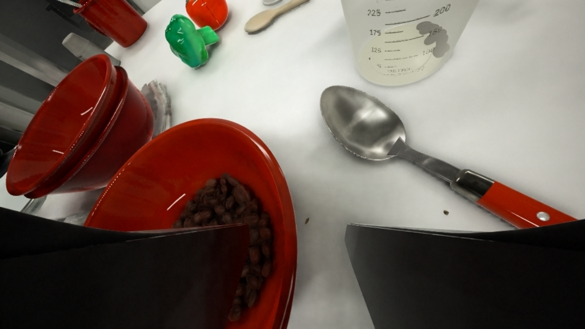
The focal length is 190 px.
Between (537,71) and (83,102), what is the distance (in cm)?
44.6

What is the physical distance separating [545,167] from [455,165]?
0.121 feet

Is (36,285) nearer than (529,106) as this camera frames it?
Yes

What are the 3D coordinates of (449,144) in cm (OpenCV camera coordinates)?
(9.7, -1.3, 11.8)

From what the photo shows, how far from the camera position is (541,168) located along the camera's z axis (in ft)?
0.322

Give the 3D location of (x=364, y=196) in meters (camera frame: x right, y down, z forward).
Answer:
(0.047, 0.021, 0.125)

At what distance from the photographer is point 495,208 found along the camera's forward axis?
0.303 ft

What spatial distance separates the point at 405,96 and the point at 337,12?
0.433ft

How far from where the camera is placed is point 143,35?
0.405m

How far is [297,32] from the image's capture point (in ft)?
0.700

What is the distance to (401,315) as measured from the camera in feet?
0.164

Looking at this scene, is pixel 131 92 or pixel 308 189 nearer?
pixel 308 189

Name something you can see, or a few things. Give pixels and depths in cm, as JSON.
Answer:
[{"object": "stacked red bowls", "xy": [88, 98], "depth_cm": 25.2}, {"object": "wooden spoon", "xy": [255, 25], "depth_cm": 24.7}, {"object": "green broccoli", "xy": [179, 34], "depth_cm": 22.8}, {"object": "red mug", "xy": [122, 28], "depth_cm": 38.0}]

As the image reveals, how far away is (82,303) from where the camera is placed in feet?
0.073

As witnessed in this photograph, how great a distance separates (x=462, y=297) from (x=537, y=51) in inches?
6.95

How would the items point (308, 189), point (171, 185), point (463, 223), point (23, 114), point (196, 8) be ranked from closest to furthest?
1. point (463, 223)
2. point (308, 189)
3. point (171, 185)
4. point (196, 8)
5. point (23, 114)

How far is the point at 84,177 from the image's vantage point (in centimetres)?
18.1

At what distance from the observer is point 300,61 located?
7.67 inches
